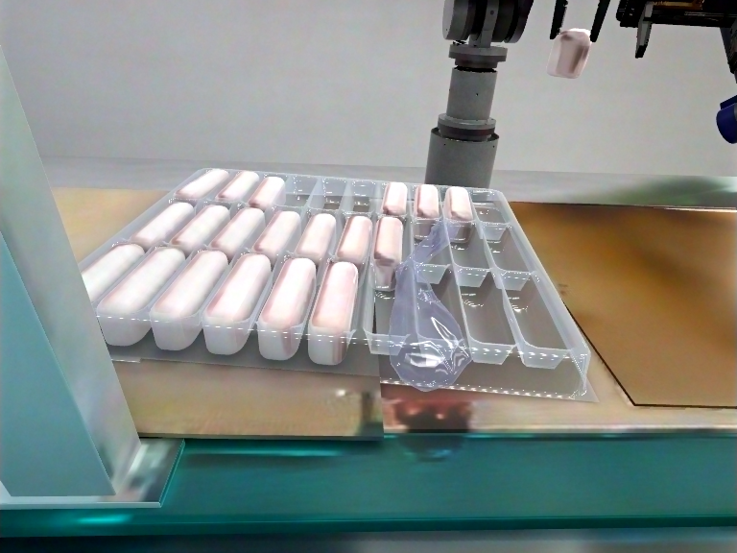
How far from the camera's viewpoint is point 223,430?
27.9cm

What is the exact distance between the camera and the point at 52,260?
186 mm

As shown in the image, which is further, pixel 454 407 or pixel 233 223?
pixel 233 223

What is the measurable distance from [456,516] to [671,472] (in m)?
0.148

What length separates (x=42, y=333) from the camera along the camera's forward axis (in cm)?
18.3

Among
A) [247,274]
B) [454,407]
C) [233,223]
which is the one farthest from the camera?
[233,223]

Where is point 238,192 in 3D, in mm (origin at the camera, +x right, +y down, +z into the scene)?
(-160, -103, 533)

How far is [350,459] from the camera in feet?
0.905

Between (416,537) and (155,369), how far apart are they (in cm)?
21.6

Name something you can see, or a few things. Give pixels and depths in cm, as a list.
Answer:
- rounded block (562, 54): 37.8 cm
- crumpled plastic bag (422, 332): 31.3 cm

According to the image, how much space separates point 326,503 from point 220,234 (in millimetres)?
279

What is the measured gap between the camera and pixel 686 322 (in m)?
0.407

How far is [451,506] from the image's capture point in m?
0.252

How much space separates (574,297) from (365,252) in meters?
0.215

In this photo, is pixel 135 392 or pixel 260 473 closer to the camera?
pixel 260 473

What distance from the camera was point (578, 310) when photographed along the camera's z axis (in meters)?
0.415

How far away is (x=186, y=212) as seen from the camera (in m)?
0.482

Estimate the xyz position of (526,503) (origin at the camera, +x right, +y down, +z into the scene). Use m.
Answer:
(0.093, 0.134, 0.256)
